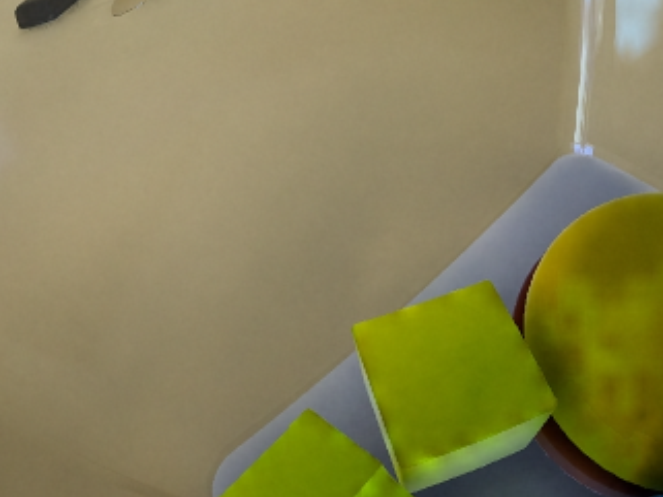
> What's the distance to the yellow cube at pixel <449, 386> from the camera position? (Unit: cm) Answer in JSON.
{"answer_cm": 7.8}
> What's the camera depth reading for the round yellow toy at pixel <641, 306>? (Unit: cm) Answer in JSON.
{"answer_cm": 7.4}
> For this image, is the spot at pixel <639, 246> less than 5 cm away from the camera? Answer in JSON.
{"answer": false}
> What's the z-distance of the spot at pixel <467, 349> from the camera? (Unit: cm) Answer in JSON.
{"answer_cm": 8.2}
